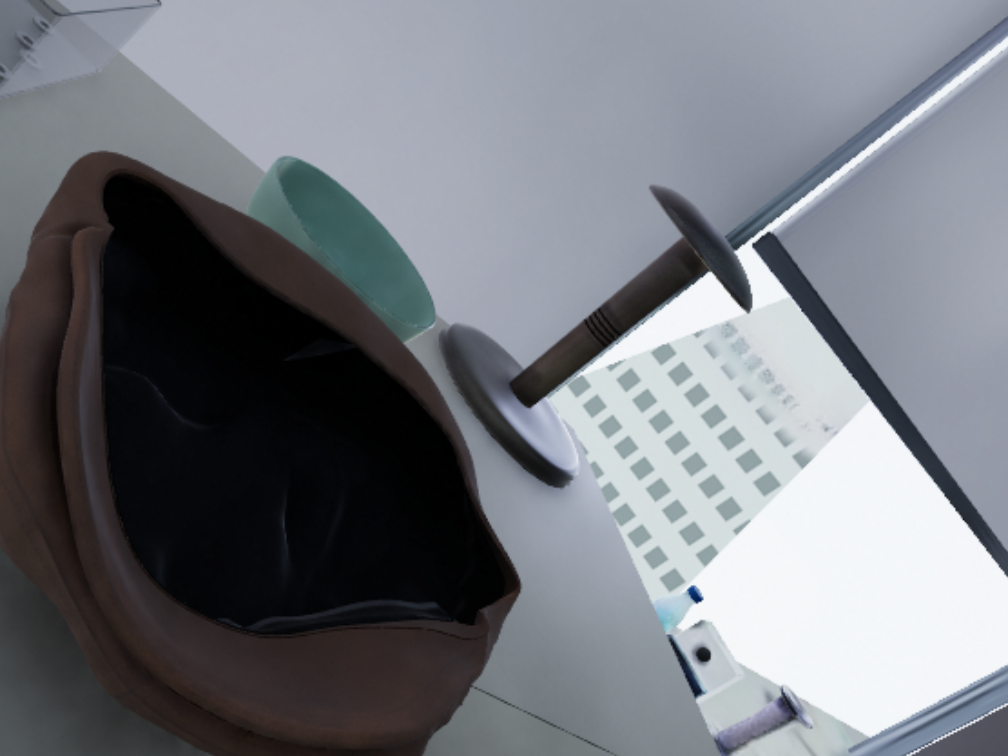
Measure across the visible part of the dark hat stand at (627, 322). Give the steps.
Real size ~ 22.4 cm
Edges: (482, 424), (732, 250)
Size in pixels = sqrt((732 - 482)**2 + (424 - 250)**2) = 305 px
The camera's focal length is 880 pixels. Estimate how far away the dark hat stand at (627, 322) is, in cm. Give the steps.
Distance from the camera = focal length * real size / size in pixels = 880 * 22.4 / 305 = 64.6 cm
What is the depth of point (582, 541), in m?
0.679
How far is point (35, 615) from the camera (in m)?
0.255
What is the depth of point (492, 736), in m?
0.402
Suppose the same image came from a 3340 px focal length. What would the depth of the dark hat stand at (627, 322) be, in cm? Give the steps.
Distance from the camera = focal length * real size / size in pixels = 3340 * 22.4 / 305 = 245.3 cm
